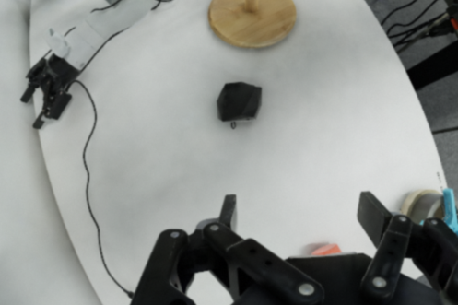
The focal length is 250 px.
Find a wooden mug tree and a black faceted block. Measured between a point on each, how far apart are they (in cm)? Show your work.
Wooden mug tree: pixel (252, 26), depth ≈ 38.6 cm
Black faceted block: pixel (246, 99), depth ≈ 35.3 cm
Difference in the image plane ≈ 15.4 cm
Depth difference = 38.6 − 35.3 = 3.3 cm
Total distance = √(difference in the image plane² + depth difference²) = √(15.4² + 3.3²) = 15.7 cm
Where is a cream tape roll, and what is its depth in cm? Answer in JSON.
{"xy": [412, 199], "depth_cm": 39.0}
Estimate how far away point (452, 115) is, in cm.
113.6
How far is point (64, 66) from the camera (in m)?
0.34
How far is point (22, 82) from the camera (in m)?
0.38
